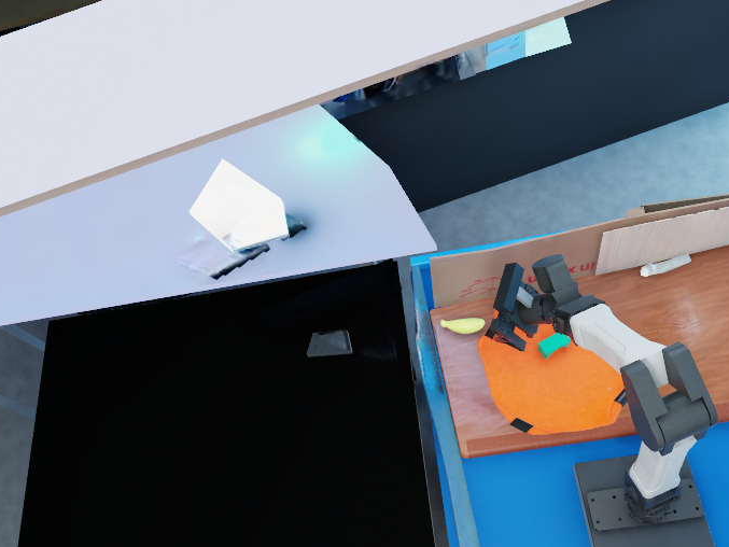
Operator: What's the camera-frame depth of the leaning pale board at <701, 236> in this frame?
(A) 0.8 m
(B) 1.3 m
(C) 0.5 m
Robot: (B) 1.3 m
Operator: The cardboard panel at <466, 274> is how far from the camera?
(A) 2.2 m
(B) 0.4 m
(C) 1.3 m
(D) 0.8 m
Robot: (C) 1.3 m
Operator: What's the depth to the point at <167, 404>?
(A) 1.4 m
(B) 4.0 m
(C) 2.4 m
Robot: (A) 1.4 m
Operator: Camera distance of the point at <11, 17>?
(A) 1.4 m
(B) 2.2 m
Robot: (B) 2.2 m
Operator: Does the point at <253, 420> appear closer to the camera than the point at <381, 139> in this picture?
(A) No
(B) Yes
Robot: (B) Yes
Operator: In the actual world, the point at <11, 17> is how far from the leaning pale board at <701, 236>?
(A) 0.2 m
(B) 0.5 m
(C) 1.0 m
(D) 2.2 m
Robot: (D) 2.2 m
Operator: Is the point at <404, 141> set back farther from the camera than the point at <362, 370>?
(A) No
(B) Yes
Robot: (B) Yes
